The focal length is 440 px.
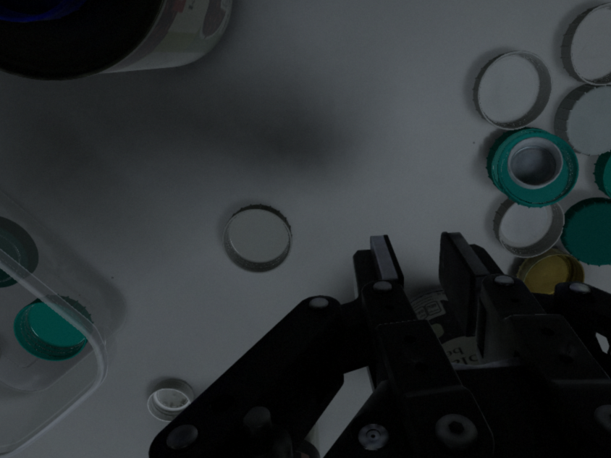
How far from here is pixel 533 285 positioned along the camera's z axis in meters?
0.28

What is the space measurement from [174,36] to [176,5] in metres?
0.02

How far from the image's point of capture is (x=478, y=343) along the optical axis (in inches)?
5.01

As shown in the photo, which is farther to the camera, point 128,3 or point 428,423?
point 128,3

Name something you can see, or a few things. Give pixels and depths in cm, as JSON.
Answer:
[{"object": "white cap", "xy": [609, 52], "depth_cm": 22.7}]

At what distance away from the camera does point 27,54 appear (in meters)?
0.14

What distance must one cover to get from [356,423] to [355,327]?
0.121ft

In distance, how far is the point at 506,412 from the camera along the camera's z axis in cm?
8.1

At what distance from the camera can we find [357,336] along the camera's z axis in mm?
119

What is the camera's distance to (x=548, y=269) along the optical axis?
276mm

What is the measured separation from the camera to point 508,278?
120 mm

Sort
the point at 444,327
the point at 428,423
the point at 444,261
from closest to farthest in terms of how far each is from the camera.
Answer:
the point at 428,423 → the point at 444,261 → the point at 444,327

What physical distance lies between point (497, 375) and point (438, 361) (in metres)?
0.01

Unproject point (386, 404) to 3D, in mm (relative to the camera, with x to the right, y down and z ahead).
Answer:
(16, 34, 86)

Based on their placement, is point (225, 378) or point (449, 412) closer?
point (449, 412)

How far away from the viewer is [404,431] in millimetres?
79

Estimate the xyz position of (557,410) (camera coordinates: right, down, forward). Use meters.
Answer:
(0.044, 0.032, 0.075)
